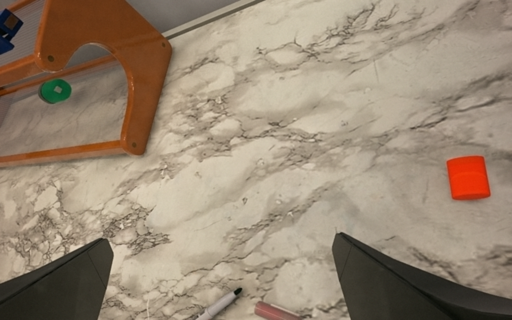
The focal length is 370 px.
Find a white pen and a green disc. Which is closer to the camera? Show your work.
White pen: at (209, 312), depth: about 34.6 cm
Green disc: at (58, 93), depth: about 60.2 cm
Compare the depths: 34.6 < 60.2
Closer: white pen
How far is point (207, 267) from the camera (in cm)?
38.0
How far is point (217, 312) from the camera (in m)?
0.346
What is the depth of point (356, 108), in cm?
36.5
